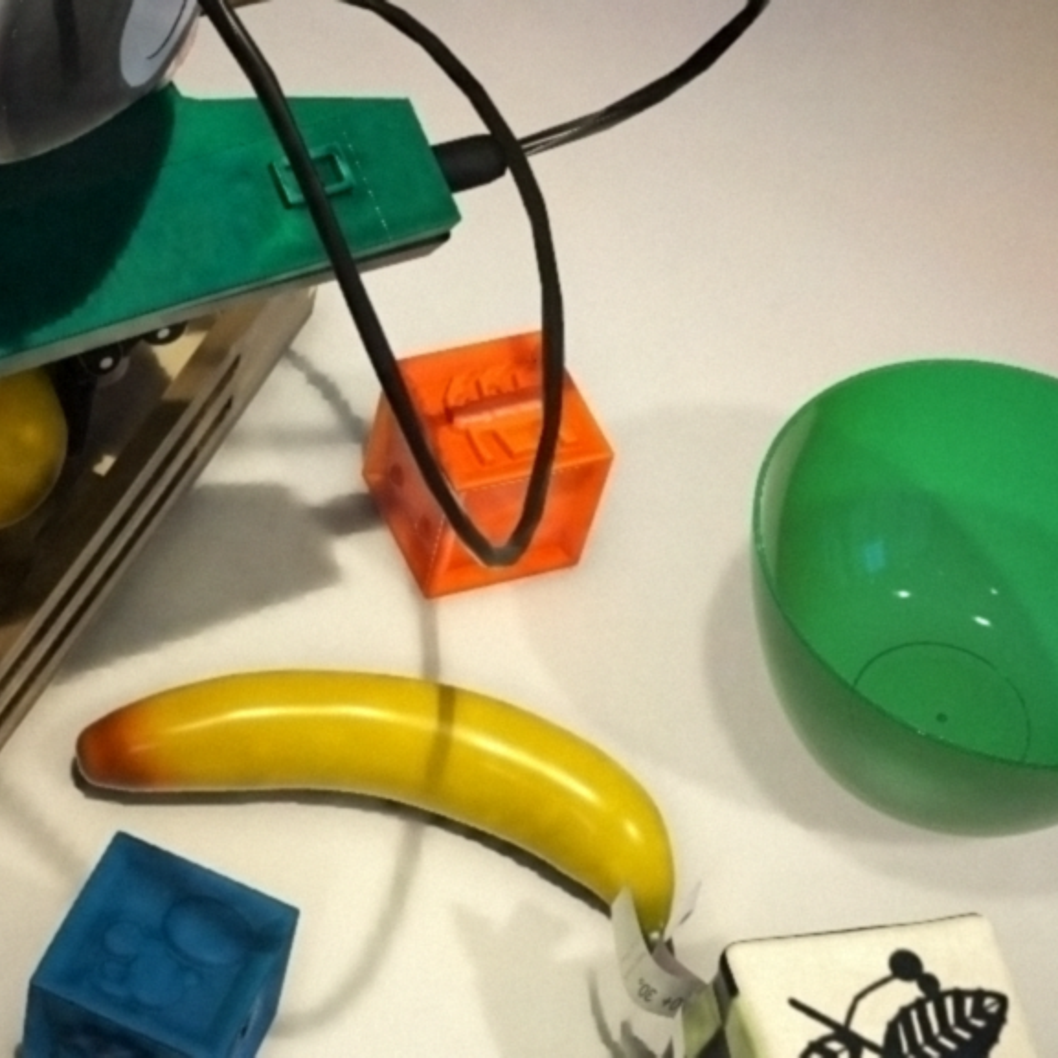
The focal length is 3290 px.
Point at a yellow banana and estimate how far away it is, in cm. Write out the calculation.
Pixel: (219, 722)
Opposite edges: (148, 696), (672, 856)
Size in the image = sqrt((672 - 148)^2 + (856 - 696)^2) = 548 px
True size: about 15.6 cm
Distance = focal length * true size / size in the image = 3290 * 15.6 / 548 = 93.7 cm
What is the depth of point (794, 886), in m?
0.970
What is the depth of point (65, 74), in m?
0.691
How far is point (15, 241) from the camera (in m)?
0.789
